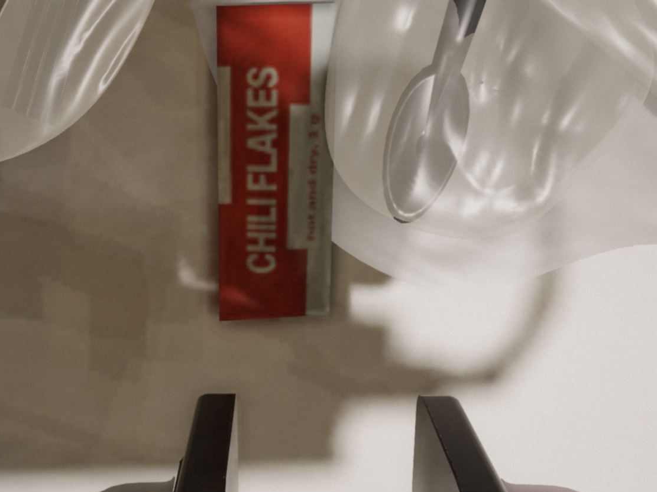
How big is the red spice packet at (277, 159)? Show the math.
Real size: about 6.6 cm
Edge pixels: (276, 4), (279, 317)
Size in pixels = sqrt((279 - 276)^2 + (317 - 4)^2) = 313 px
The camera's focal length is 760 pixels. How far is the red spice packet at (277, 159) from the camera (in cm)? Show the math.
Depth = focal length * real size / size in pixels = 760 * 6.6 / 313 = 16.0 cm
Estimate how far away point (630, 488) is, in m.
0.183
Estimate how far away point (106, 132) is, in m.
0.159
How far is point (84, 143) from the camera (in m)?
0.160
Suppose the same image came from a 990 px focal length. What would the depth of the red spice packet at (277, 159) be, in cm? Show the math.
Depth = focal length * real size / size in pixels = 990 * 6.6 / 313 = 20.9 cm
